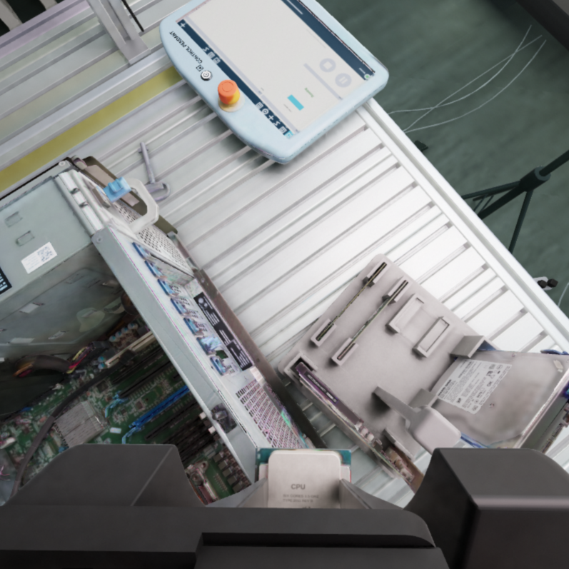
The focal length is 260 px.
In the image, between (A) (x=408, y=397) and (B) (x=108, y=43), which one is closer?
(A) (x=408, y=397)

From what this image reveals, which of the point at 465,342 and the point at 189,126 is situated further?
the point at 189,126

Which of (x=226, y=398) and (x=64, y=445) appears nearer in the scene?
(x=226, y=398)

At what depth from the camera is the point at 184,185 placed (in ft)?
1.39

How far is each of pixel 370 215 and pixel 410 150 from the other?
0.12 meters

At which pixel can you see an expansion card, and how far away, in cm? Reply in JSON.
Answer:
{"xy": [338, 410], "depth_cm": 25.5}

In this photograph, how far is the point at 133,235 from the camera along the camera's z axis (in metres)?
0.25

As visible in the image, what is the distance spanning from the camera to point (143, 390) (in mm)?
336

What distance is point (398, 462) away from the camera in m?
0.25

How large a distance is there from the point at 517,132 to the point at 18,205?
1.90 metres

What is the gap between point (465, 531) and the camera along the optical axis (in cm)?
3.3

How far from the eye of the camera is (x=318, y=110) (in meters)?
0.39

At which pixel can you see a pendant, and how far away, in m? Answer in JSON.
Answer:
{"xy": [289, 86], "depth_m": 0.400}

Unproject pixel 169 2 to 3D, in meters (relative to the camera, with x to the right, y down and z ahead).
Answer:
(-0.189, -0.472, 0.500)

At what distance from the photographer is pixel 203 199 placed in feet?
1.36

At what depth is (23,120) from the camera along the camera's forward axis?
0.47 m

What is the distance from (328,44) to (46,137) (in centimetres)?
45.8

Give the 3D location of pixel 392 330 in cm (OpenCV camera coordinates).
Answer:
(15.0, 6.6, 34.0)

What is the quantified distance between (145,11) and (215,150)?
0.952ft
